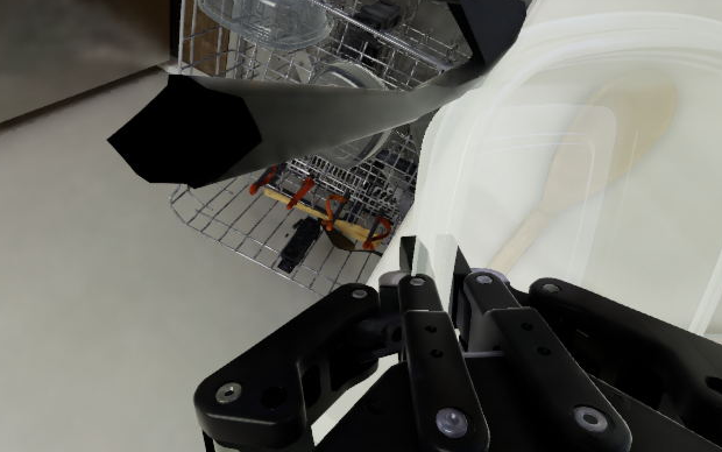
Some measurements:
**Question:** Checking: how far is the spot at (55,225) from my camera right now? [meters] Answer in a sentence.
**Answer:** The distance between the lens and the spot at (55,225) is 0.867 m.

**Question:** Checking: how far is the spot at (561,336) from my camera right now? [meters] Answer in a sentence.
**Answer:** The distance between the lens and the spot at (561,336) is 0.128 m.

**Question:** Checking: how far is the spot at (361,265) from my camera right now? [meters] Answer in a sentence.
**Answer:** The distance between the lens and the spot at (361,265) is 1.090 m.

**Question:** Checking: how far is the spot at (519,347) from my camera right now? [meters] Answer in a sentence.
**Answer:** The distance between the lens and the spot at (519,347) is 0.090 m.

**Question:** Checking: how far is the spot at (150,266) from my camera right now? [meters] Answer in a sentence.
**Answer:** The distance between the lens and the spot at (150,266) is 0.877 m.

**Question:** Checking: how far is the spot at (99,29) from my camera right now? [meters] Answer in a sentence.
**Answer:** The distance between the lens and the spot at (99,29) is 1.077 m.

